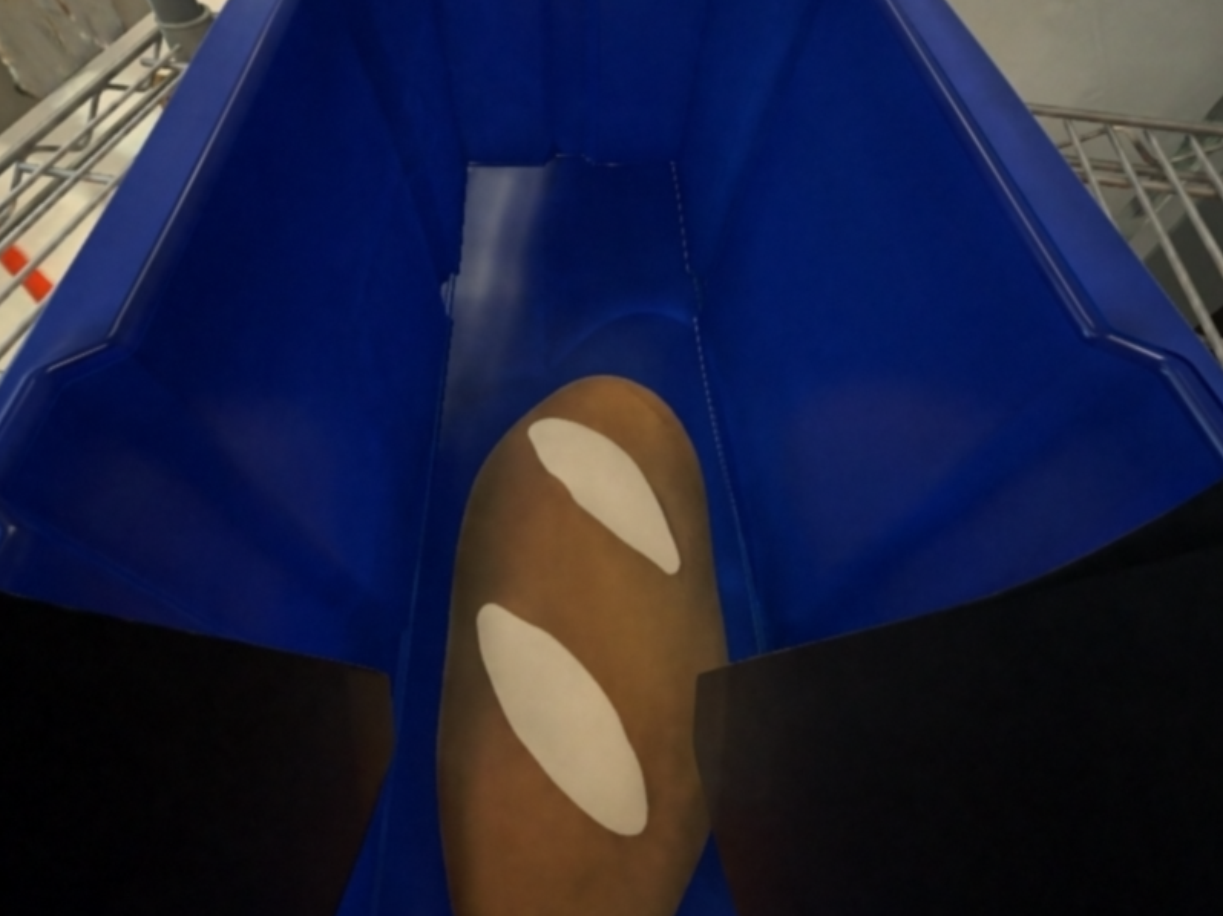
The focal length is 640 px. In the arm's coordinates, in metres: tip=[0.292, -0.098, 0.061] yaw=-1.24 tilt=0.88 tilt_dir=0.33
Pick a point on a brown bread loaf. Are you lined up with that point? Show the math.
Brown bread loaf: at (590, 832)
Spot straight below the gripper: (549, 746)
Offset right in the image ≈ 0.008 m
Offset up in the image ≈ -0.013 m
Image right, in the arm's axes = (cos(yaw), sin(yaw)) = (cos(-1.24), sin(-1.24)) = (0.325, -0.946)
Image up, in the arm's axes = (-sin(yaw), cos(yaw)) = (0.946, 0.325)
Move = offset right × image right + offset up × image up = 0.008 × (0.325, -0.946) + (-0.013) × (0.946, 0.325) = (-0.010, -0.012) m
New position = tip + move = (0.292, -0.098) + (-0.010, -0.012) = (0.282, -0.110) m
Length of the move = √((-0.010)² + (-0.012)²) = 0.016 m
Lined up (within 0.02 m)? 0.016 < 0.02, so yes
